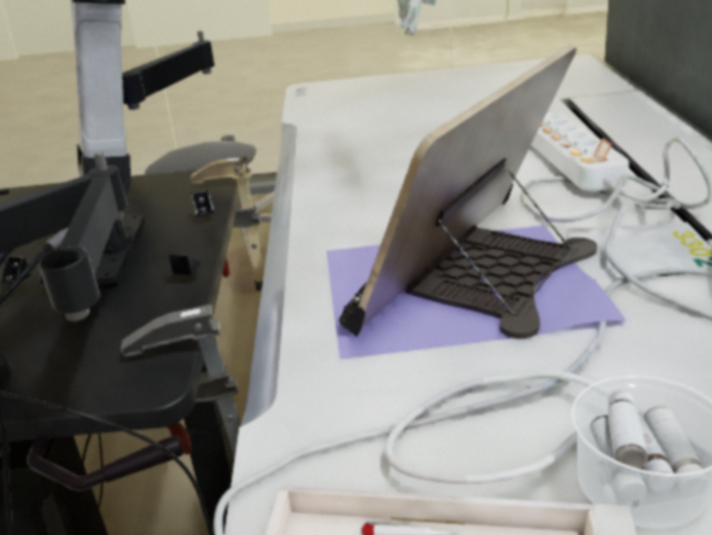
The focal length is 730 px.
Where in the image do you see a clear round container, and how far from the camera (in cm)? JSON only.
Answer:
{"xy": [657, 495], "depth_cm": 56.4}

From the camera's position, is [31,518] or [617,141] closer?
[31,518]

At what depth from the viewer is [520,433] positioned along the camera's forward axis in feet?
2.280

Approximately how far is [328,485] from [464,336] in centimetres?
26.2

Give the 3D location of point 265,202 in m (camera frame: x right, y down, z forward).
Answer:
(-0.344, -0.245, 2.738)

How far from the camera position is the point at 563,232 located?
1.037 meters

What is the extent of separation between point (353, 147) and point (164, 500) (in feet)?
2.909

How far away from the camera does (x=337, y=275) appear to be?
3.205 feet

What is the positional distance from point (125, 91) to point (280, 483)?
78.6 centimetres

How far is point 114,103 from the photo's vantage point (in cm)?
93.7

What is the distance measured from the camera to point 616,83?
63.73 inches

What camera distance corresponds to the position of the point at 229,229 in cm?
112.4

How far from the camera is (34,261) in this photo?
88.2cm

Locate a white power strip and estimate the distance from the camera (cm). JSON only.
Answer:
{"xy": [591, 167], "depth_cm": 110.2}

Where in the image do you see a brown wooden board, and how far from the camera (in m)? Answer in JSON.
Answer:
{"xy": [438, 195], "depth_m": 0.803}

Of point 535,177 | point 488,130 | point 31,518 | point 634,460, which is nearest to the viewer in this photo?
point 634,460

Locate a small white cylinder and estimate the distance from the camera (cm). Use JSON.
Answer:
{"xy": [628, 441], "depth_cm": 57.8}

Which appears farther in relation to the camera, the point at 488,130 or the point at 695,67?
the point at 695,67

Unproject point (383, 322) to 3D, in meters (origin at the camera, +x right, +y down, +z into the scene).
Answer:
(0.032, 0.065, 0.872)

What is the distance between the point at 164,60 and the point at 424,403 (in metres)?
0.839

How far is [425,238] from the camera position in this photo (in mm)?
862

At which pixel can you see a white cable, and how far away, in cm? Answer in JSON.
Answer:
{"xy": [610, 258], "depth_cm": 92.3}
